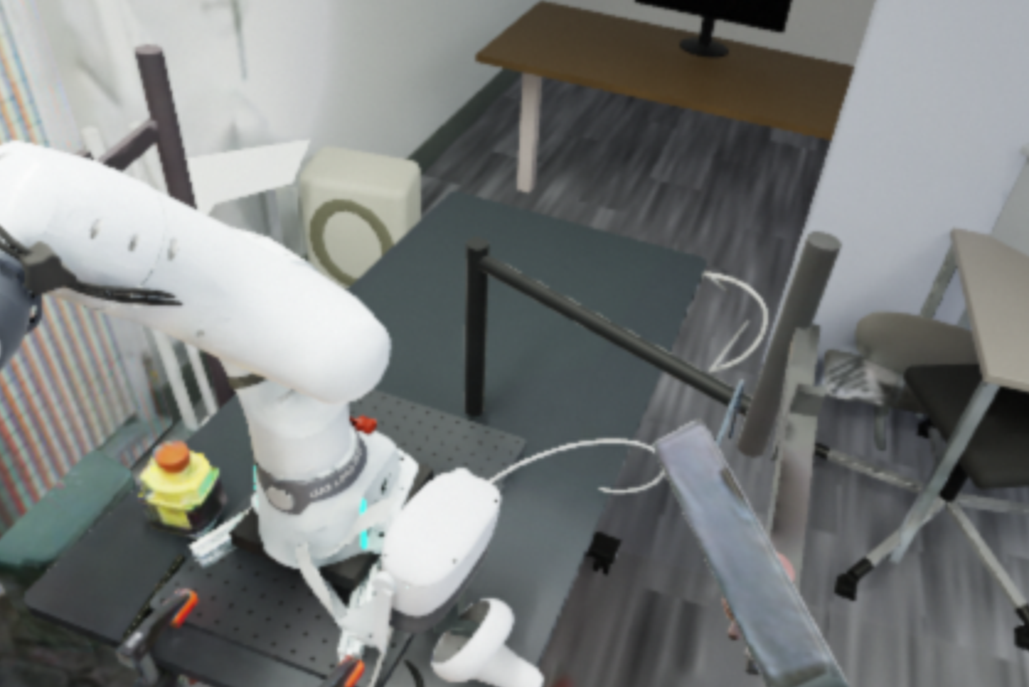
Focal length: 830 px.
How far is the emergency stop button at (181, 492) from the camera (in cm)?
102.6
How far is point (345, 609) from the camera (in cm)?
101.1
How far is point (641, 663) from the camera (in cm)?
202.7
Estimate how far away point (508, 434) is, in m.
1.293
